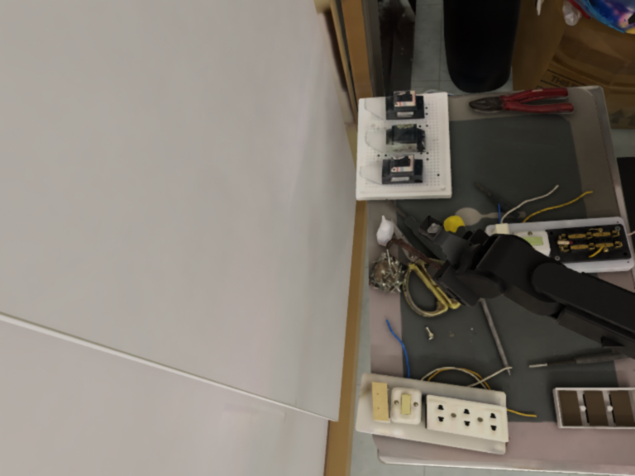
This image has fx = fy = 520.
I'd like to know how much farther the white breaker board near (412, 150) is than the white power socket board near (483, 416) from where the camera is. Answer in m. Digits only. 0.229
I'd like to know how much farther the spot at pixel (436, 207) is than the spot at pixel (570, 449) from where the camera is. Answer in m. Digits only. 0.188
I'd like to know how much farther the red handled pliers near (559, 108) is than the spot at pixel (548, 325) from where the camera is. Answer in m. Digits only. 0.133
